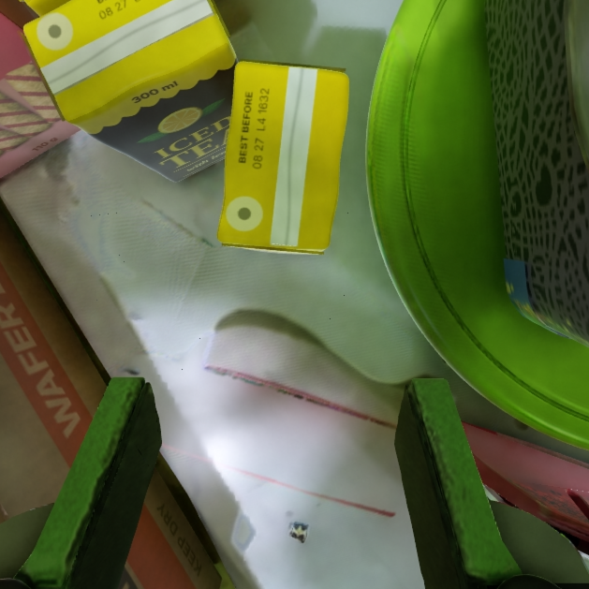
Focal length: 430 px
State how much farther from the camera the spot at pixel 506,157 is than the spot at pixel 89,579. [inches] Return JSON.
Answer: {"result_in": 4.6}
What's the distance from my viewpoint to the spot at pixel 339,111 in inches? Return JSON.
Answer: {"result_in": 5.8}
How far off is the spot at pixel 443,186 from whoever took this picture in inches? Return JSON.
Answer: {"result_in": 8.1}
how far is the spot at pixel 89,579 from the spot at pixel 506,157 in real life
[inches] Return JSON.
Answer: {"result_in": 7.7}
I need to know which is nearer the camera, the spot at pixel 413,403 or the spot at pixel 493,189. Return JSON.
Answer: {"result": "spot at pixel 413,403"}
